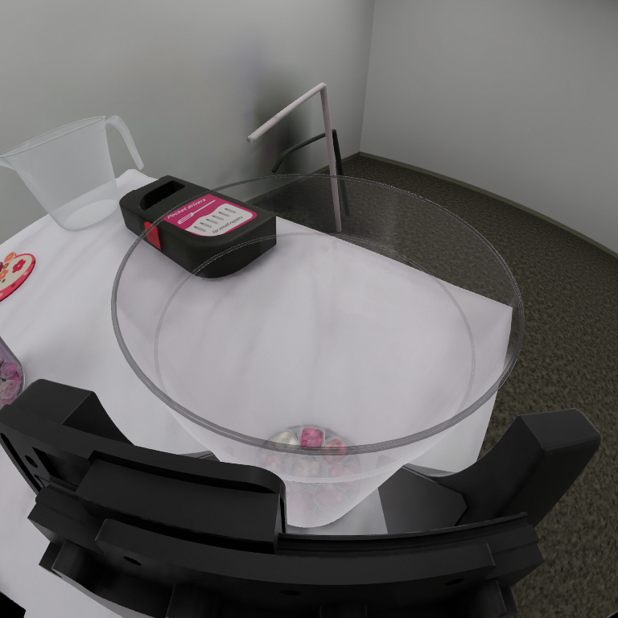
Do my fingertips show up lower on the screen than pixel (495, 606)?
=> no
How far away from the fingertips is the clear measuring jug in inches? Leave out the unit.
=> 17
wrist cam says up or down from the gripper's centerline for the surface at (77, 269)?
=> up
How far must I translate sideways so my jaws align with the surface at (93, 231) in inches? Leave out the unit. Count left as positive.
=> 12
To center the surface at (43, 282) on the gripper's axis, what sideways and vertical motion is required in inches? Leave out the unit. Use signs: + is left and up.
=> 13, 2
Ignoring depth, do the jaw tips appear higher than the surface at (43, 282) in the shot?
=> no
